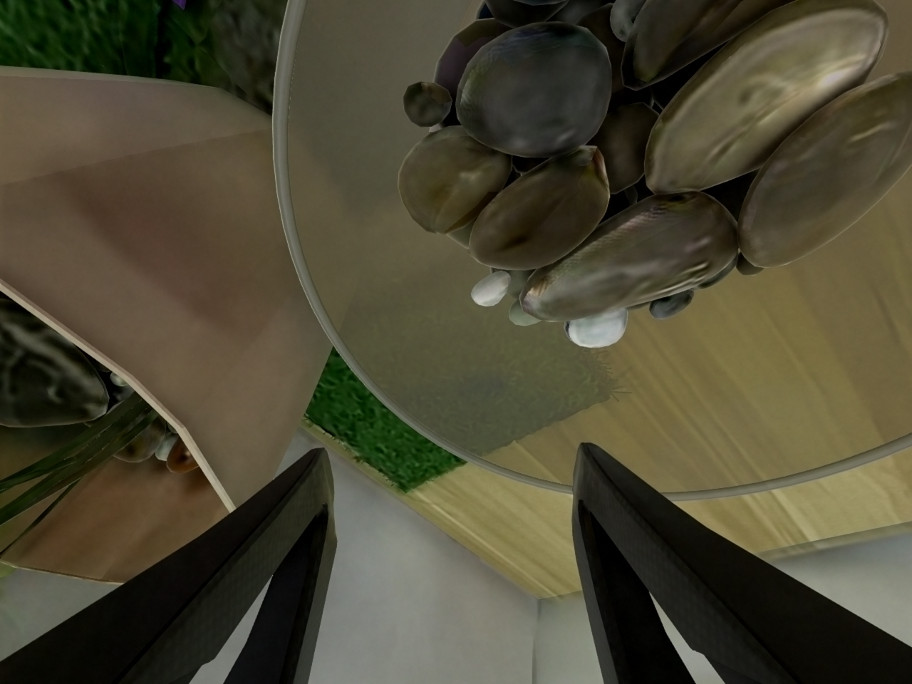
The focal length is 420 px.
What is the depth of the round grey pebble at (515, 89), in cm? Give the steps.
Real size ≈ 4.3 cm
Edges: (457, 89), (611, 89)
Apparent size = 611 - 457 = 154 px
Depth = focal length · real size / apparent size = 420 · 4.3 / 154 = 11.7 cm
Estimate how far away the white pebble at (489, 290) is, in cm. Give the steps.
Real size ≈ 1.8 cm
Edges: (474, 301), (510, 277)
Apparent size = √((510 - 474)² + (301 - 277)²) = 43 px
Depth = focal length · real size / apparent size = 420 · 1.8 / 43 = 17.6 cm
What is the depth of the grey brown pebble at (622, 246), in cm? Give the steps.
Real size ≈ 3.4 cm
Edges: (613, 215), (641, 303)
Apparent size = √((641 - 613)² + (303 - 215)²) = 92 px
Depth = focal length · real size / apparent size = 420 · 3.4 / 92 = 15.5 cm
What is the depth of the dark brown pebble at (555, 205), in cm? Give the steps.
Real size ≈ 4.9 cm
Edges: (480, 262), (605, 169)
Apparent size = √((605 - 480)² + (262 - 169)²) = 156 px
Depth = focal length · real size / apparent size = 420 · 4.9 / 156 = 13.2 cm
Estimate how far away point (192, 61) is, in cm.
21.6
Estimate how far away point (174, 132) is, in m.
0.15
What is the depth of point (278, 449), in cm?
15.3
